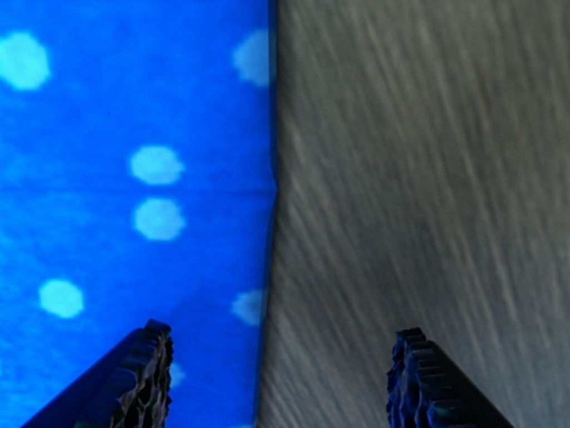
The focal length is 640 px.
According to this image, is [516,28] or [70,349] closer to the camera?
[516,28]

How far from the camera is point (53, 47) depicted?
9.5 centimetres

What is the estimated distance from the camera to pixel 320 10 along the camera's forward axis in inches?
3.86

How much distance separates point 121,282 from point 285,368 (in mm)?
41

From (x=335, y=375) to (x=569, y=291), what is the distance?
0.166 ft

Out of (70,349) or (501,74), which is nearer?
(501,74)

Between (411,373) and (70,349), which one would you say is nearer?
(411,373)

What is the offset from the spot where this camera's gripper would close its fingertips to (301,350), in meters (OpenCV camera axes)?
(0.004, 0.004, 0.034)

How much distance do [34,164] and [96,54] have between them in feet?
0.072

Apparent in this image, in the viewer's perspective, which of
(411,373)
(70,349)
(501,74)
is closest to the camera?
(411,373)

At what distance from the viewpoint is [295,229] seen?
0.387 feet

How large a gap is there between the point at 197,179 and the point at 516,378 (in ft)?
0.274

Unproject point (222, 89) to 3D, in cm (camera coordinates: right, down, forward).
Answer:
(-1.0, -1.9, 9.9)

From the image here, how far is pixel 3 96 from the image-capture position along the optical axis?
9.8 centimetres

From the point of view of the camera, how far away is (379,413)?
144 millimetres

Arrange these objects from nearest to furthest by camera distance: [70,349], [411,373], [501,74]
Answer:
[411,373]
[501,74]
[70,349]

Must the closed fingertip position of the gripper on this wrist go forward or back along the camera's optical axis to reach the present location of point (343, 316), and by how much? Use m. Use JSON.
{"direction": "forward", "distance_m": 0.030}

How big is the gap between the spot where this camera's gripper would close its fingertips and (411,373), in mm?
24

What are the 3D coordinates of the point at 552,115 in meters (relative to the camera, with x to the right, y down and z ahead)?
(0.045, -0.017, 0.108)

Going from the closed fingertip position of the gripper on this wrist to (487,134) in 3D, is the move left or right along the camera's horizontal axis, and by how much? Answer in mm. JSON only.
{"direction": "right", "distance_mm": 35}

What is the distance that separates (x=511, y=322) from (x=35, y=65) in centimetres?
10.1

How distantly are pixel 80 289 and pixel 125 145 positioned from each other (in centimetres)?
3.1

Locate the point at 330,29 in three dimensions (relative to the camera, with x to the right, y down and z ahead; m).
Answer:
(0.007, -0.029, 0.100)

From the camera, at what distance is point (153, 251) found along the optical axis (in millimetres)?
114

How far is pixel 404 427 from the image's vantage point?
8.3 cm

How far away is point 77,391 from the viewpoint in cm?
7.3

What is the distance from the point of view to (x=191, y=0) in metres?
0.092
